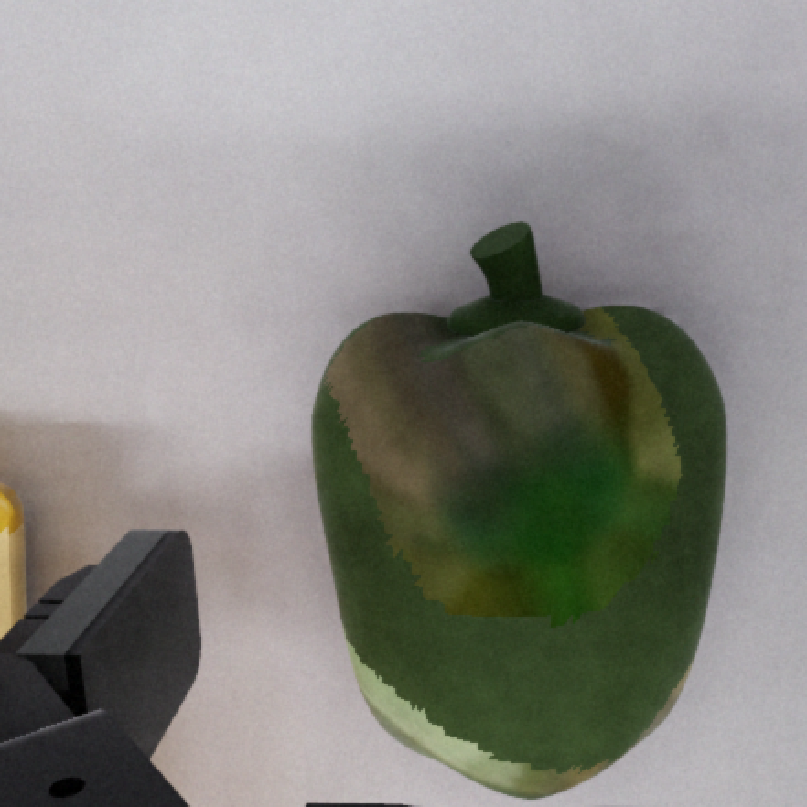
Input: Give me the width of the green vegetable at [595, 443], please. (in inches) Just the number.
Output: 2.4
